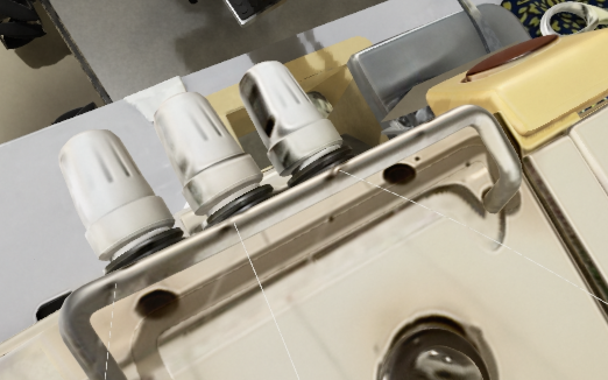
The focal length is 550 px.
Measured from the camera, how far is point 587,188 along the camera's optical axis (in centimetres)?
16.0

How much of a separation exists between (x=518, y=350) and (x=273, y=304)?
0.217 ft

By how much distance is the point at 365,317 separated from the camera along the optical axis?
140 mm

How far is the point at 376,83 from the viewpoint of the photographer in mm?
275

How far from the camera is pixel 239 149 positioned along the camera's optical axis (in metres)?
0.17

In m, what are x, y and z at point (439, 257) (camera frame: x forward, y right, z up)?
(0.147, 0.036, -0.018)

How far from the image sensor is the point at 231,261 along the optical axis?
14.2 cm

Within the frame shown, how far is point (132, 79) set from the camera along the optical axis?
0.79 m

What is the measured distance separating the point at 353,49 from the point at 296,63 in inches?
1.73

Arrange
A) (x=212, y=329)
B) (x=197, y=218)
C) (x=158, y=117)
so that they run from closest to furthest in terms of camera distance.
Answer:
(x=212, y=329) < (x=158, y=117) < (x=197, y=218)

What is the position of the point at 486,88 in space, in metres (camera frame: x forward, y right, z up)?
(0.168, 0.057, 0.032)

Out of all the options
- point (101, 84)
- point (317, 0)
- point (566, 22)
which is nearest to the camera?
point (566, 22)

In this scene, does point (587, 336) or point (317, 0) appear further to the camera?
point (317, 0)

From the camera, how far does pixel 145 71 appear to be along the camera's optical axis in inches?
31.51

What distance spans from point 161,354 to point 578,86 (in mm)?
142

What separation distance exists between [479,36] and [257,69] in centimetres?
16.9

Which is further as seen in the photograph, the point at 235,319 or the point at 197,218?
the point at 197,218

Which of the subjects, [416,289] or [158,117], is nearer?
[416,289]

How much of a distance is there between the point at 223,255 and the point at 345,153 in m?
0.05

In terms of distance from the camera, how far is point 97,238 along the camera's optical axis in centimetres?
15.2

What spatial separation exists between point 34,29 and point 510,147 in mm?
1069

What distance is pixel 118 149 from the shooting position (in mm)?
160

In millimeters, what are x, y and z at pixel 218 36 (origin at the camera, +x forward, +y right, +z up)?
(835, -130, 234)
